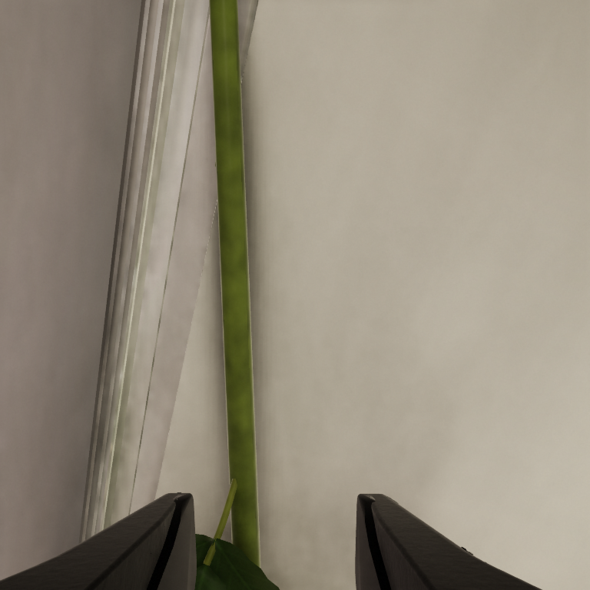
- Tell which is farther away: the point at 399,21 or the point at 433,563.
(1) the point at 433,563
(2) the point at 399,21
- (2)
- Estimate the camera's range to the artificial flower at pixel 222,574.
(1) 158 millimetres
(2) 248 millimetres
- (1)
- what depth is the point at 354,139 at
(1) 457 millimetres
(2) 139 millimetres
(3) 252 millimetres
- (2)
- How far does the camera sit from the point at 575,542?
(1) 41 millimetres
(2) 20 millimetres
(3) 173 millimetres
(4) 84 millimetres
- (3)
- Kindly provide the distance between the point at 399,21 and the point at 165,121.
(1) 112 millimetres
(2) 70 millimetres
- (2)
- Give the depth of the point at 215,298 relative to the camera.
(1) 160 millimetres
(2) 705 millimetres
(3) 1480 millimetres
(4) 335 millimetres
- (1)
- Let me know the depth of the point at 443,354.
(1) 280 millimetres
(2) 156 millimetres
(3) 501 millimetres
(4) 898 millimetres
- (2)
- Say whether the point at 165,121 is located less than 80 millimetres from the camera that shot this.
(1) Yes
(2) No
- (2)
